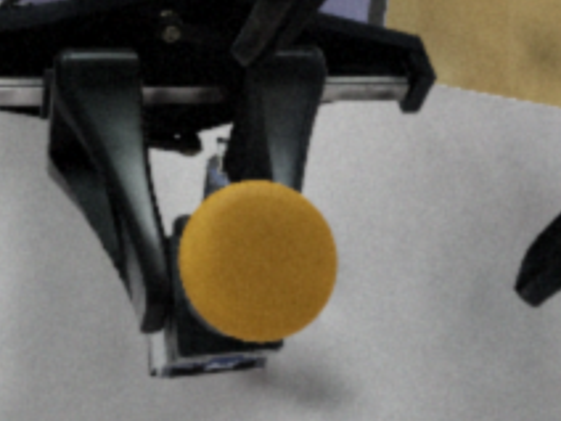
The z-distance from the camera to the surface at (x=244, y=86) is 0.34 m.
Relative to the camera, the surface at (x=292, y=112) sits at a depth of 0.33 m.
The yellow button located at (x=239, y=308) has a depth from the camera of 0.26 m.
From the camera's viewpoint, the farther of the surface at (x=488, y=14) and the surface at (x=228, y=350) is the surface at (x=488, y=14).
Of the surface at (x=83, y=107) and the surface at (x=400, y=27), the shallower in depth is the surface at (x=83, y=107).
The distance between the lens and the surface at (x=244, y=223) is 0.27 m.
Measured in 3D, the distance from the yellow button located at (x=239, y=308) to the surface at (x=244, y=223) is 0.02 m.
